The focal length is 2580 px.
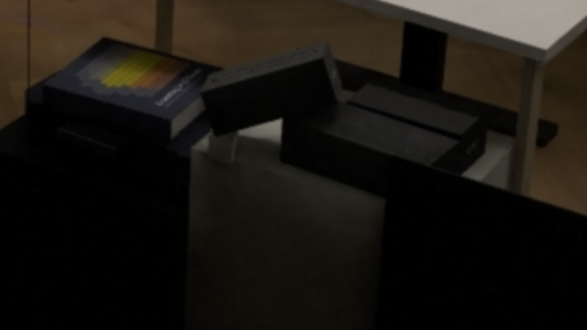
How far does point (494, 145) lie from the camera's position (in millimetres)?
4054

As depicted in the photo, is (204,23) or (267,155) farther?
(204,23)

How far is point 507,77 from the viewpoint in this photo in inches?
214.16

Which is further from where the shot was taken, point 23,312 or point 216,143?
point 23,312

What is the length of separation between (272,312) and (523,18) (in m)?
0.606

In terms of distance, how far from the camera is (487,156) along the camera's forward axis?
13.189ft

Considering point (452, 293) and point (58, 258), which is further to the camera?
point (58, 258)

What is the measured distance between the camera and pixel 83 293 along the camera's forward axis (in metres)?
4.254

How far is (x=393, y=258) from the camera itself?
3.878 meters

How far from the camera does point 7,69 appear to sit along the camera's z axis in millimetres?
5357

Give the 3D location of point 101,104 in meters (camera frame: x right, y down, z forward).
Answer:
(-0.308, -0.098, 4.141)

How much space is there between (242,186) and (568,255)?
1.822 feet

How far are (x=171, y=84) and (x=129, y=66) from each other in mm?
92

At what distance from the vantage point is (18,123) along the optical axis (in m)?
4.312

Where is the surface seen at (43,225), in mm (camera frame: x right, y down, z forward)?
(-410, 100, 4240)

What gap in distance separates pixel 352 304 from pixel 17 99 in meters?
1.466

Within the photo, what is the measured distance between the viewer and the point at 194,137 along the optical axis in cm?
413.5
